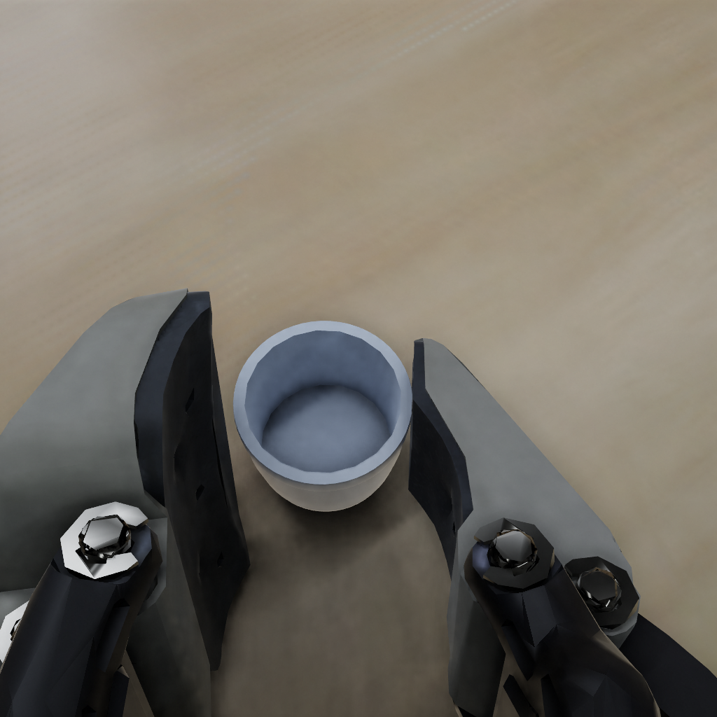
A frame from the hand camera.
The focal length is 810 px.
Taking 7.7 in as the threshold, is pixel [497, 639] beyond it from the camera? No
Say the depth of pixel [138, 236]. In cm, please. Approximately 17.4 cm
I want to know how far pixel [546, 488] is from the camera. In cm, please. Approximately 10.2 cm
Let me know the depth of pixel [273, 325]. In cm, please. Approximately 16.4 cm
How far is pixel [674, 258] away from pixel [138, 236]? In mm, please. Approximately 115 mm
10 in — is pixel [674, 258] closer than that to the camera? Yes
